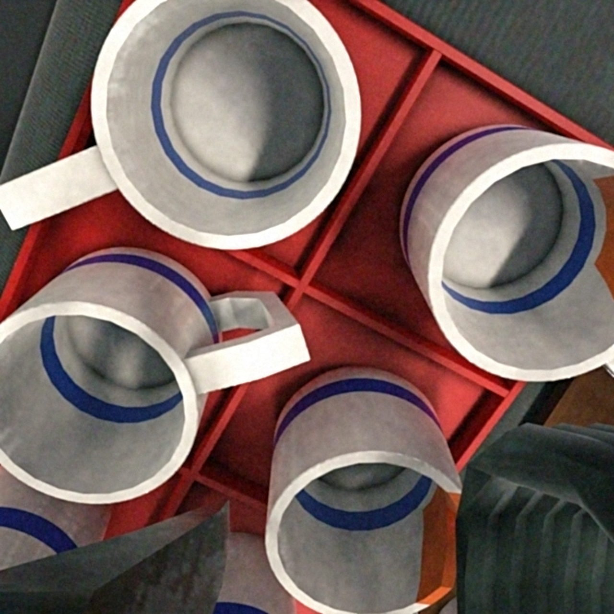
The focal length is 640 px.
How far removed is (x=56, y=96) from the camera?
204 mm

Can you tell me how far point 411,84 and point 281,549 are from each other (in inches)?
5.26

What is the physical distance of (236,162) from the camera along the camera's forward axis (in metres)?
0.188

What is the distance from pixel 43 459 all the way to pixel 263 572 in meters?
0.093

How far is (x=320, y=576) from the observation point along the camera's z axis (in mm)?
187

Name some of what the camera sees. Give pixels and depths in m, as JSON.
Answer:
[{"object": "cup", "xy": [210, 76], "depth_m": 0.180}]

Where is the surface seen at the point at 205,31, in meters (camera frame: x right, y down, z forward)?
(-0.027, -0.074, 0.173)

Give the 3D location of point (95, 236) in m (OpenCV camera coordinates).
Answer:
(-0.066, -0.022, 0.202)

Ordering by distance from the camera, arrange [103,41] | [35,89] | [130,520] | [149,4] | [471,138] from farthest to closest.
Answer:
[130,520] → [35,89] → [103,41] → [471,138] → [149,4]

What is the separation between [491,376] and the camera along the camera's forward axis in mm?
214

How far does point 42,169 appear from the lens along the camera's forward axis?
140 mm

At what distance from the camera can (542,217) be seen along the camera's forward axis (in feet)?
0.636

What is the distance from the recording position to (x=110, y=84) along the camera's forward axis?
0.133m

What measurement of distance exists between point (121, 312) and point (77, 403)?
0.060m

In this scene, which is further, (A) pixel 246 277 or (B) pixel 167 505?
(B) pixel 167 505

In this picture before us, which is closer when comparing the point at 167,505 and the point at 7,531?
the point at 7,531

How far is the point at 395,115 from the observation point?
180 mm
